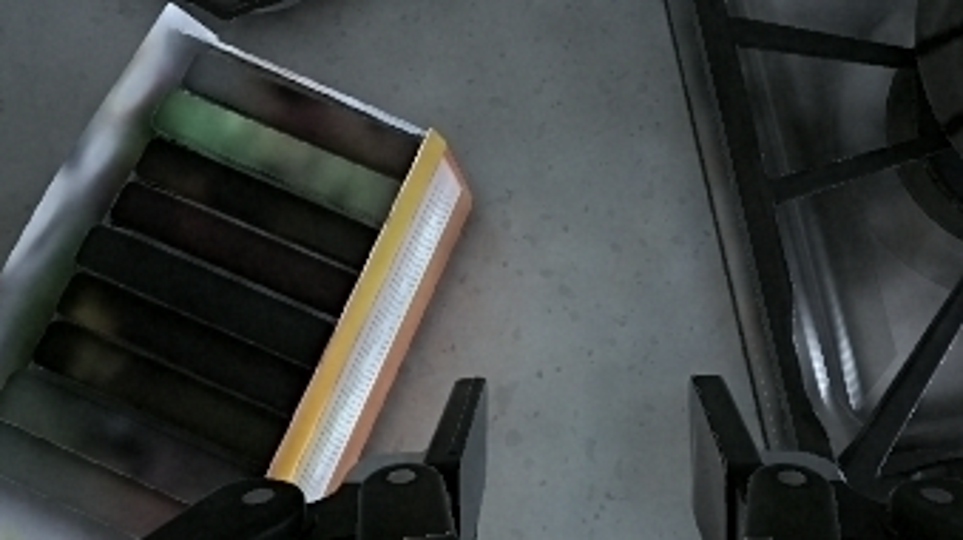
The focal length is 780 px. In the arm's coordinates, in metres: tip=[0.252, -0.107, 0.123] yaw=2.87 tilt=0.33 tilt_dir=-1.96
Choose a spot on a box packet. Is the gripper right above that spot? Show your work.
Box packet: at (41, 413)
Spot straight below the gripper: (561, 372)
Error right in the picture ≈ -0.142 m
Error up in the picture ≈ -0.003 m
Picture right, in the arm's axes = (cos(yaw), sin(yaw)) = (cos(2.87), sin(2.87)) = (-0.963, 0.268)
Picture up, in the arm's axes = (-sin(yaw), cos(yaw)) = (-0.268, -0.963)
Move = error right · picture right + error up · picture up = -0.142 · (-0.963, 0.268) + (-0.003) · (-0.268, -0.963) = (0.138, -0.035) m
Goal = tip + move = (0.252, -0.107) + (0.138, -0.035) = (0.390, -0.142) m
Length of the move = √(0.138² + (-0.035)²) = 0.142 m
Lined up (within 0.02 m)? 0.142 ≥ 0.02, so no
